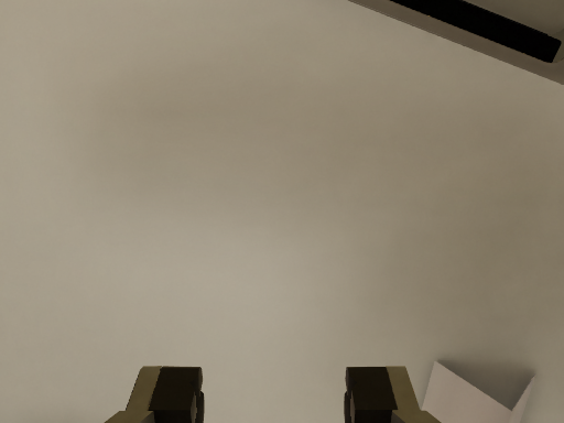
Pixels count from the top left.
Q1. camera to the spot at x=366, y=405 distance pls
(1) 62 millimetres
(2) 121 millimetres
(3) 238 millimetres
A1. (2)

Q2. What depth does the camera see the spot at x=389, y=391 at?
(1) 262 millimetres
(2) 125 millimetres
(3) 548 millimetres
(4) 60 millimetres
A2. (2)

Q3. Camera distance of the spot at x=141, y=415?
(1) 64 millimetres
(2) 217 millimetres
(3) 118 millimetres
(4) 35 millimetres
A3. (3)

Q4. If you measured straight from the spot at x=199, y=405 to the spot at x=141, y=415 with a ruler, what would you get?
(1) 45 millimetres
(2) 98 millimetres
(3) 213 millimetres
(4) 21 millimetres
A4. (4)

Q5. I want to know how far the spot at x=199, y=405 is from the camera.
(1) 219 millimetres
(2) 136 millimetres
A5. (2)

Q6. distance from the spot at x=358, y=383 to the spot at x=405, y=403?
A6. 12 millimetres.

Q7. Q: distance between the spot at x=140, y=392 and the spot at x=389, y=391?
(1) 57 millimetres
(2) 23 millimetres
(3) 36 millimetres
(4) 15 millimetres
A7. (1)

